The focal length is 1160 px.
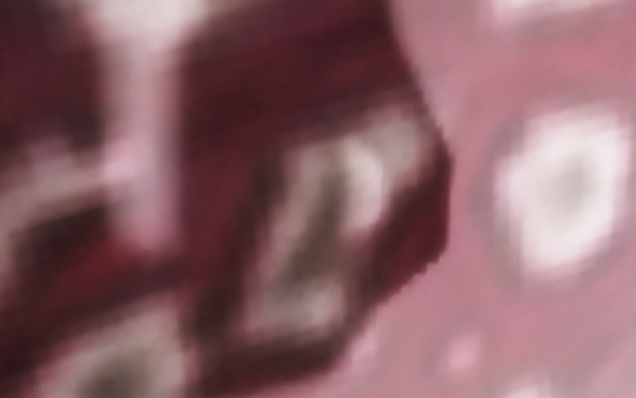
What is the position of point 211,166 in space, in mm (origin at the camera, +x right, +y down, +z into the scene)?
(-12, -4, 135)

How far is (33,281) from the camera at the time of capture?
13.0 centimetres

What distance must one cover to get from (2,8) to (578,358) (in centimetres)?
9.6

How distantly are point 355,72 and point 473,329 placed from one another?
4.3 cm

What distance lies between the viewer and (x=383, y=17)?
13.6cm

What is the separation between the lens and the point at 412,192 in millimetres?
148

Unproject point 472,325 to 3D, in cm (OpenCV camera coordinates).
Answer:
(2.1, 1.7, 16.0)

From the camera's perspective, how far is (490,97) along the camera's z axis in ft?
0.482

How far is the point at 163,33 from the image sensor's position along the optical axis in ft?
0.413

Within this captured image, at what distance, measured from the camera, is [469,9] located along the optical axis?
0.140 m

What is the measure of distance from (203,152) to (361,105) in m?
0.020

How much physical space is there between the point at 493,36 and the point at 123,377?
0.061 meters

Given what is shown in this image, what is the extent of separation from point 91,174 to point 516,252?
0.199 ft

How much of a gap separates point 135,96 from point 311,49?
0.021 metres

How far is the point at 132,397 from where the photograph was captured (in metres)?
0.142

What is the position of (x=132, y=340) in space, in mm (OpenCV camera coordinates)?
(-22, 17, 139)

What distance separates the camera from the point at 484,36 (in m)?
0.143

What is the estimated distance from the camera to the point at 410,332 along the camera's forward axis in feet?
0.513
